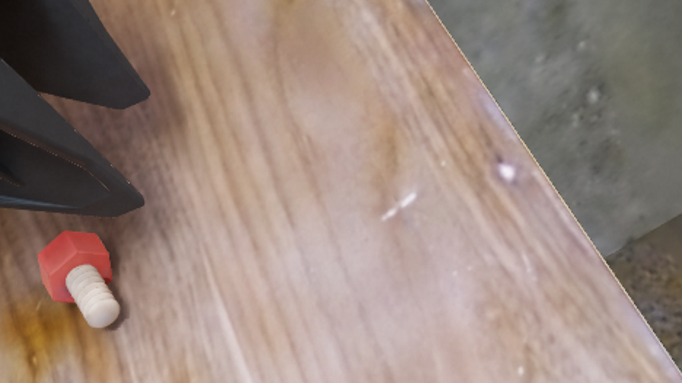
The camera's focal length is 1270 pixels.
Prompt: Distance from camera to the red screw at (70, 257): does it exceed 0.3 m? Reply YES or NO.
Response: YES

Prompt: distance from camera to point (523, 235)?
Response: 0.371 m

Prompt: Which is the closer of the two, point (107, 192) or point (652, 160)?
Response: point (107, 192)

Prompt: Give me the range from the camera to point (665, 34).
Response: 1.173 m

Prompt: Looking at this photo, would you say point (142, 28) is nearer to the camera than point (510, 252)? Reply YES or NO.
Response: NO

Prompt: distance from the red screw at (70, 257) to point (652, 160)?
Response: 0.961 m

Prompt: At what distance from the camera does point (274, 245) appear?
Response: 0.414 m

